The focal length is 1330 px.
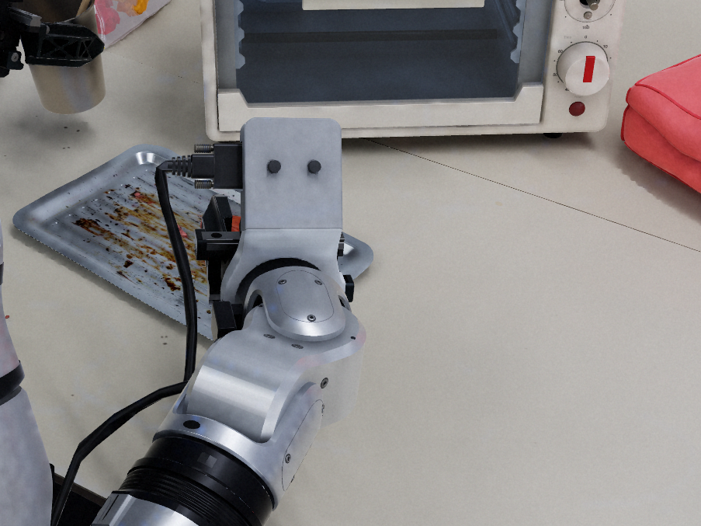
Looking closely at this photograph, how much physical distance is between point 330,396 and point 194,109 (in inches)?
19.34

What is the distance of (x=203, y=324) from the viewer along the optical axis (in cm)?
83.0

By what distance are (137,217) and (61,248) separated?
6.3 cm

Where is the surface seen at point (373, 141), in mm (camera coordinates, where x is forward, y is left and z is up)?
(1017, -17, 93)

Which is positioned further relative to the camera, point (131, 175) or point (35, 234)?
point (131, 175)

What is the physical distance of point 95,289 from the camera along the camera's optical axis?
86.8cm

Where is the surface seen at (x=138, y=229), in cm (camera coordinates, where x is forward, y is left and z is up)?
(91.7, 14.6, 2.3)

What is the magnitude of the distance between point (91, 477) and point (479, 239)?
0.324 m

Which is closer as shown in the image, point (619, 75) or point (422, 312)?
point (422, 312)

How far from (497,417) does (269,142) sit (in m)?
0.233

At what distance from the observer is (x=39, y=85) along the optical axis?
96.1 centimetres

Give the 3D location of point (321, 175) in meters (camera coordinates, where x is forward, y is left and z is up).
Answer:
(0.660, 0.014, 0.043)

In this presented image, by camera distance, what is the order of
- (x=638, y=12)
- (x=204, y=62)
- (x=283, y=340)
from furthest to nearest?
(x=638, y=12)
(x=204, y=62)
(x=283, y=340)

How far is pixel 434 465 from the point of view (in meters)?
0.750

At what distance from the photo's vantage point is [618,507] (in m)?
0.728

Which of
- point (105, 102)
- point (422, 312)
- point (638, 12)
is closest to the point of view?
point (422, 312)

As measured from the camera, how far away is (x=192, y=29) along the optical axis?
1.154 metres

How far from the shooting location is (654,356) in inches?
32.58

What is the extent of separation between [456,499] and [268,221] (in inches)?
7.68

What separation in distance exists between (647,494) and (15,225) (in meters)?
0.453

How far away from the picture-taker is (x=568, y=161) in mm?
1001

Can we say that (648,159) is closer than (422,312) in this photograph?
No

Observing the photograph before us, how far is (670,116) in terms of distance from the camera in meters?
0.938
